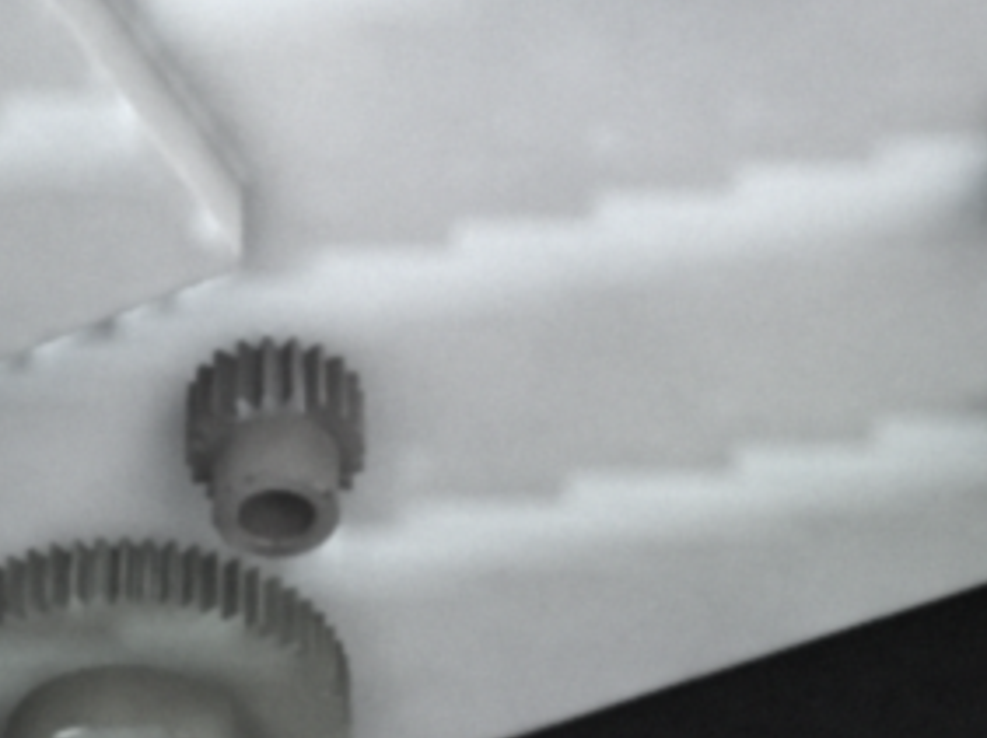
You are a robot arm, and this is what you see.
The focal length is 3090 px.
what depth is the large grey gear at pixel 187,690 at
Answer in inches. 16.4 in
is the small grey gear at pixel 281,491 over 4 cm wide no
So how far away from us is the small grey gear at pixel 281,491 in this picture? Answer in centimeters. 39.2 cm
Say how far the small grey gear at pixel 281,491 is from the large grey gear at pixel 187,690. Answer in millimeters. 41 mm
